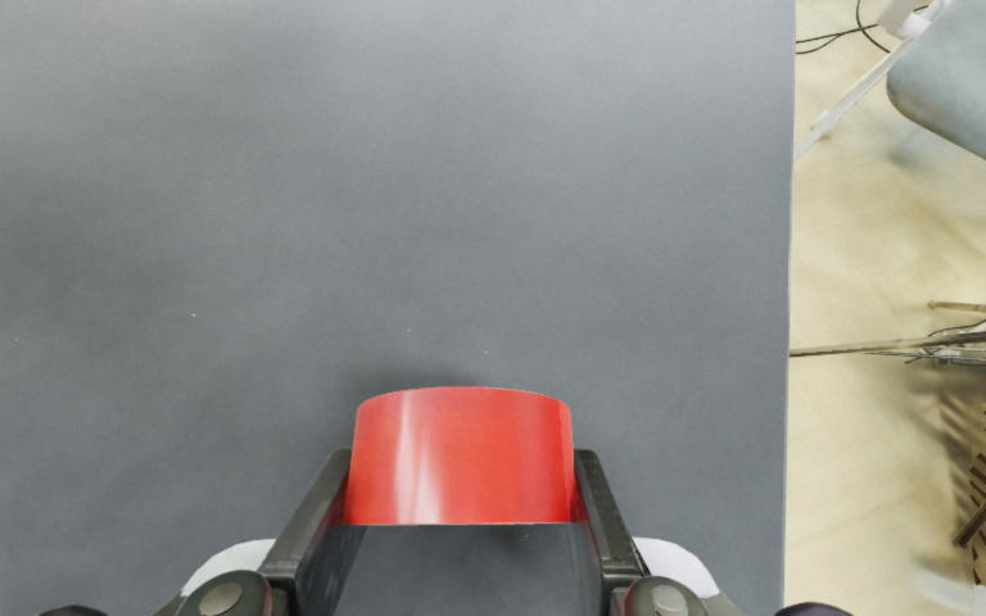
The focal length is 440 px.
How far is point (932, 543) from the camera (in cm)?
78.0
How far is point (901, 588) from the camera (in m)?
0.751
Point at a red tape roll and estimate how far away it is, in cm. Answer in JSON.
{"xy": [433, 431], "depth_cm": 8.2}
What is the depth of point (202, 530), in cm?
13.1
